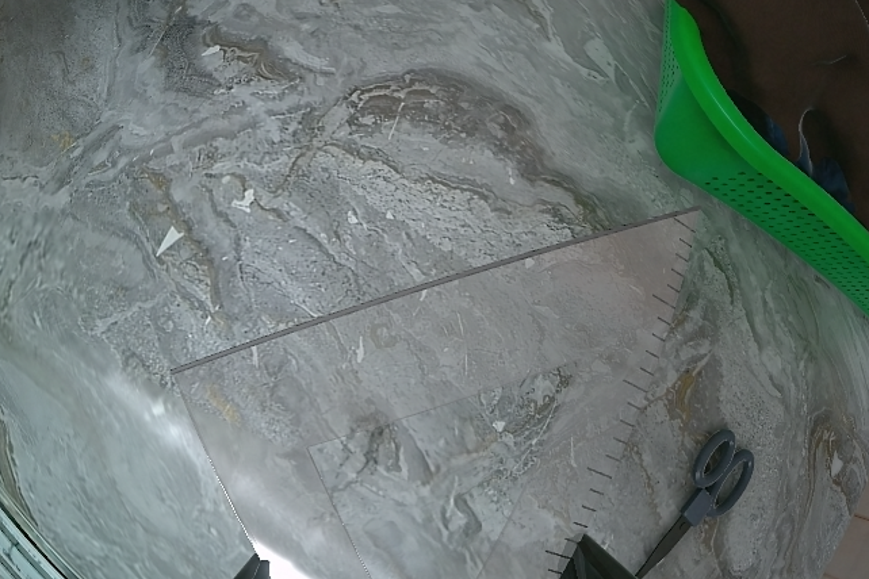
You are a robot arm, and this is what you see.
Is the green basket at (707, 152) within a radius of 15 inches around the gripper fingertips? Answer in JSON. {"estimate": true}
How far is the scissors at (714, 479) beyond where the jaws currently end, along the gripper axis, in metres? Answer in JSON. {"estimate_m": 0.090}
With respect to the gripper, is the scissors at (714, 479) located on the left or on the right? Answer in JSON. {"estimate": "right"}
